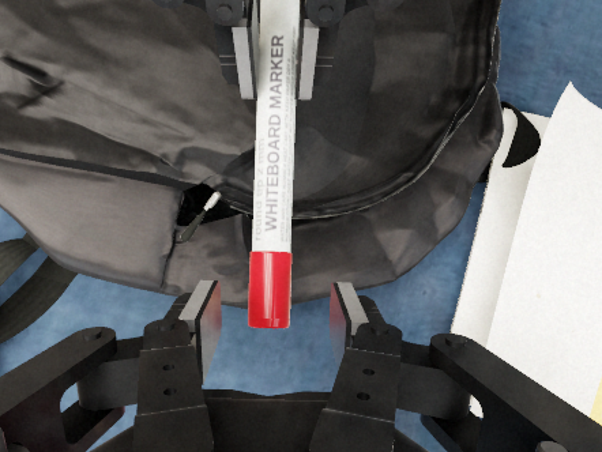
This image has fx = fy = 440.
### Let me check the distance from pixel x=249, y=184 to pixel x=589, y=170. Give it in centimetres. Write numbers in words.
Twenty-two centimetres

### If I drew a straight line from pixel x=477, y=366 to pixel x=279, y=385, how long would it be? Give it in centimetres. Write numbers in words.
Twenty-three centimetres

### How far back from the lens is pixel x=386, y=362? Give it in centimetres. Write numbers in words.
Nine centimetres

